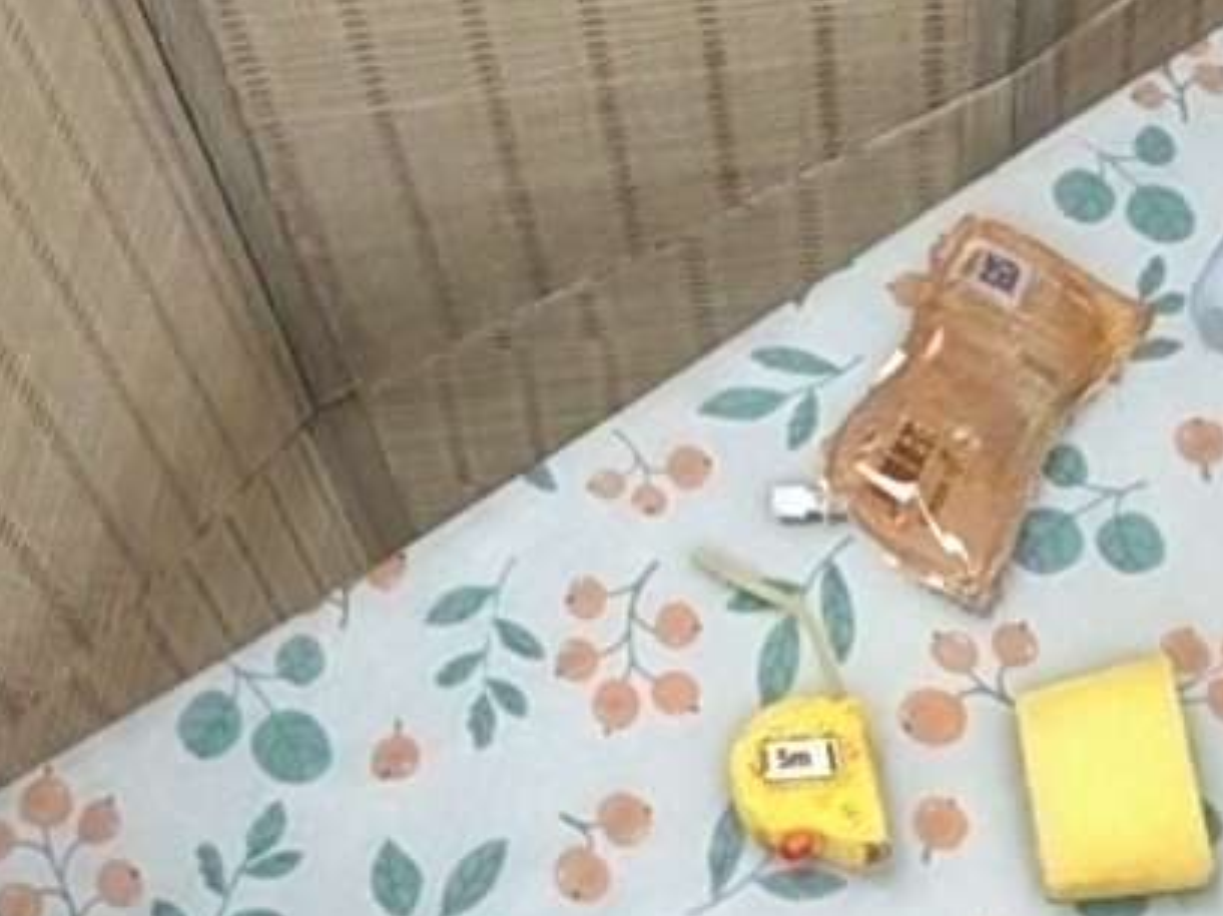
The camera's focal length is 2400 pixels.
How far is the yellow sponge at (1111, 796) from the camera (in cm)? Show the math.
Physical size ≈ 9.4 cm
Opposite edges: (1087, 675), (1132, 897)
Size in pixels = √((1132 − 1087)² + (897 − 675)²) = 227 px
Depth = focal length × physical size / size in pixels = 2400 × 9.4 / 227 = 99.4 cm
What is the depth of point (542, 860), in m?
1.02
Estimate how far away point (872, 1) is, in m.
1.38
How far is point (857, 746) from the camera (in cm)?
101.3
